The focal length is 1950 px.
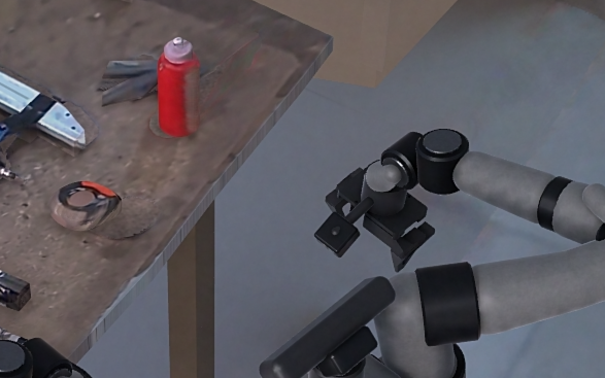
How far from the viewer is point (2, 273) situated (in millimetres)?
2702

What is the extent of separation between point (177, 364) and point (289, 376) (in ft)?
5.091

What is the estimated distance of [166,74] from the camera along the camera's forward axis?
284.7 centimetres

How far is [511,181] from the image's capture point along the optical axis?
7.480 ft

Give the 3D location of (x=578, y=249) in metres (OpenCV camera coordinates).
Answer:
(0.307, 0.068, 2.166)

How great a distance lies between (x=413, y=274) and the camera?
2154mm

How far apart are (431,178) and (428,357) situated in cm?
26.1

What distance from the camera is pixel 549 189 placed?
2255 mm

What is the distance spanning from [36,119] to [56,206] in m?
0.181

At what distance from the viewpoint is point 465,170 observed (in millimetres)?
2314

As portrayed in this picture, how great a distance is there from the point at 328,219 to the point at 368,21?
5.252 feet

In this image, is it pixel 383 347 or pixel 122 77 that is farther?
pixel 122 77

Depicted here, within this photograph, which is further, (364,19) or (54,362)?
(364,19)

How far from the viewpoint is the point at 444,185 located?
2342 mm

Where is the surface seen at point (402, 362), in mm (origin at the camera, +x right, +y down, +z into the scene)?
(111, 193, 2180)

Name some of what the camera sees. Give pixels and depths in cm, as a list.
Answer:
- dark grey strips (139,87): 302.0 cm

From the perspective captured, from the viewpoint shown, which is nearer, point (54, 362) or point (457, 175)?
point (54, 362)

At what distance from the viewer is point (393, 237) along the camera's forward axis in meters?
2.461
